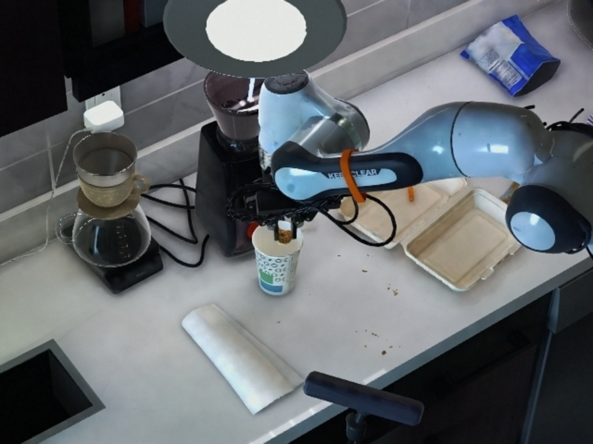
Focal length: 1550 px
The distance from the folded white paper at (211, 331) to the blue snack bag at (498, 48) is 0.94m.
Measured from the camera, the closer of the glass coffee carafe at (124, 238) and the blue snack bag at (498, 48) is the glass coffee carafe.
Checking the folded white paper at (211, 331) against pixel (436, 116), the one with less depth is pixel (436, 116).
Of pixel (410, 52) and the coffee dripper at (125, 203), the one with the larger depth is pixel (410, 52).
